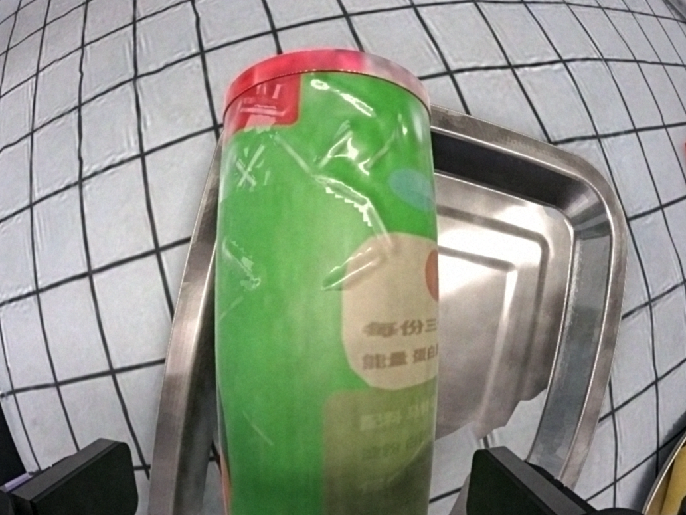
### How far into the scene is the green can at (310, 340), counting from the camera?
approximately 3.1 inches

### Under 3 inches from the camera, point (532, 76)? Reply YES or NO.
NO

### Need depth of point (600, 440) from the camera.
approximately 5.6 inches

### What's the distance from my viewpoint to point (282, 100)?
approximately 3.4 inches

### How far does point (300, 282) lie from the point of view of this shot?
approximately 3.1 inches

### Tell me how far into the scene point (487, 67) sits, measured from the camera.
approximately 6.4 inches

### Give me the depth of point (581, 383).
approximately 5.2 inches

